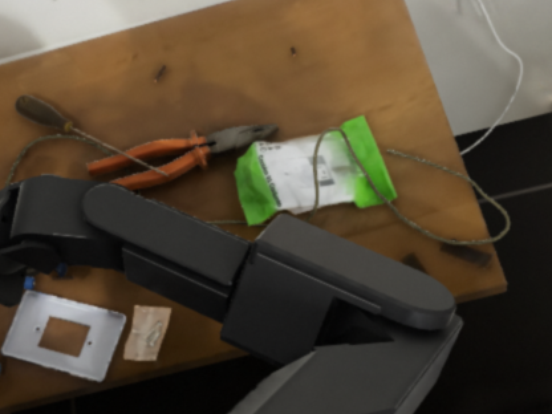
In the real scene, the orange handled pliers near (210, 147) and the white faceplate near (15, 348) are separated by 31cm, point to point.
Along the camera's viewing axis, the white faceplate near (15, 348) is 127cm out.
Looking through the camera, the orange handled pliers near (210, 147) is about 135cm away.
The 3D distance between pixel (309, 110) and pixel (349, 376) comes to 55cm.
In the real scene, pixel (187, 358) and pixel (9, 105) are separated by 40cm, point to point.
